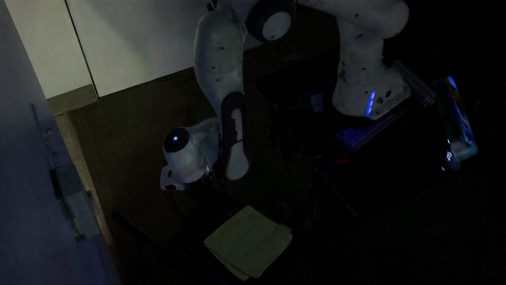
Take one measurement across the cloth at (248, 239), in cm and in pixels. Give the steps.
Actual size ≈ 20.8 cm
Endpoints: (224, 266), (269, 218)
Apparent size = √((269 − 224)² + (266 − 218)²) = 66 px
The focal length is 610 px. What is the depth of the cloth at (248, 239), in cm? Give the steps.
Distance = focal length × actual size ÷ apparent size = 610 × 20.8 ÷ 66 = 192.2 cm
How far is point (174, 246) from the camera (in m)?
1.864
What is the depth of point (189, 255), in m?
1.846
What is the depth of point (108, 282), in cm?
144.6
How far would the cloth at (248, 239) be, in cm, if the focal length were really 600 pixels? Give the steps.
Distance = focal length × actual size ÷ apparent size = 600 × 20.8 ÷ 66 = 189.1 cm
